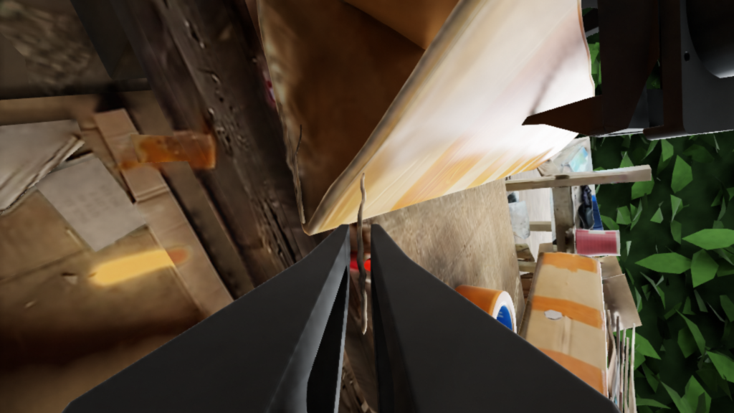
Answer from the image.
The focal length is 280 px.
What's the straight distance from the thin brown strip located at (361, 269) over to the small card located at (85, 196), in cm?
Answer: ~34.0 cm
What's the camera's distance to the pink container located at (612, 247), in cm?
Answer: ~98.2 cm
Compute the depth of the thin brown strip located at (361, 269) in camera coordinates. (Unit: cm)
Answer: ~9.2 cm
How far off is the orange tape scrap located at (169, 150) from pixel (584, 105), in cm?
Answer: ~27.5 cm
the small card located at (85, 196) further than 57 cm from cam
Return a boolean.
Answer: false
